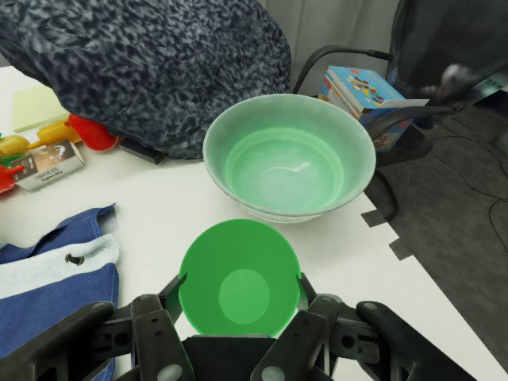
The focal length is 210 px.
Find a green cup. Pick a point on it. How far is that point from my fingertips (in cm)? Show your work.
Where the fingertips would meet: pixel (241, 281), depth ≈ 15.5 cm
Green cup: pixel (228, 275), depth ≈ 20.8 cm
Ahead = object depth − fingertip depth = 20.8 − 15.5 = 5.3 cm
Right of the fingertips ≈ -1.6 cm
Down from the fingertips ≈ 1.7 cm
Straight-line distance = √(ahead² + right² + down²) = √(5.3² + (-1.6)² + 1.7²) = 5.8 cm
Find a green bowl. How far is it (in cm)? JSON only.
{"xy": [288, 164], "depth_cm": 29.3}
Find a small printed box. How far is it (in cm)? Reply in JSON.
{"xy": [48, 165], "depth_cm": 28.8}
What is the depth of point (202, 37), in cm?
29.4
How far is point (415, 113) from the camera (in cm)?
58.6
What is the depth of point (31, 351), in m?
0.068
